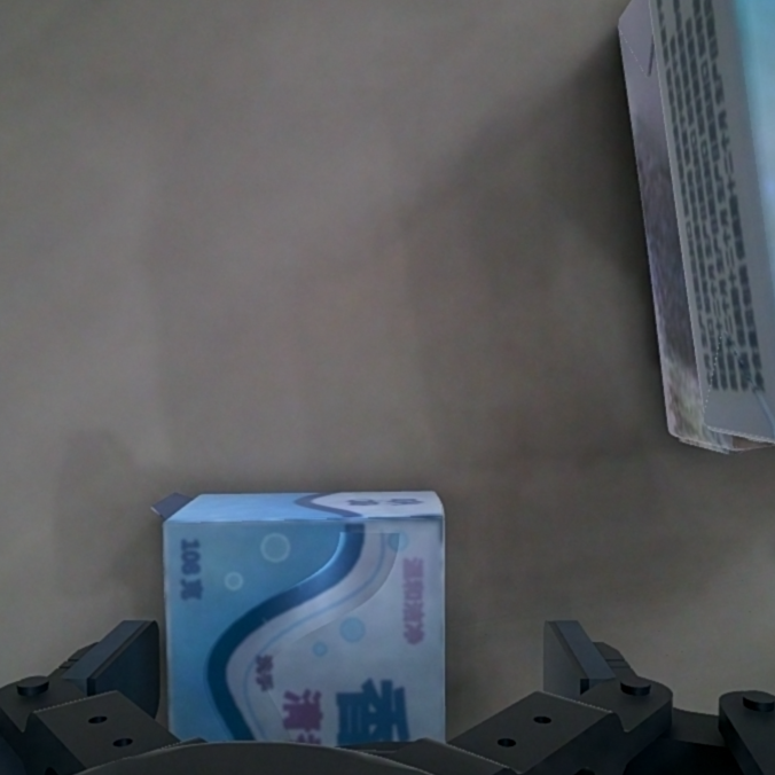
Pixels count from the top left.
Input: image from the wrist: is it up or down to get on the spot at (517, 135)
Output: up
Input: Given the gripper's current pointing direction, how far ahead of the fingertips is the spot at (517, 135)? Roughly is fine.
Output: 2 centimeters
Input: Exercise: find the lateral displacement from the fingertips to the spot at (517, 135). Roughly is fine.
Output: 4 centimeters right
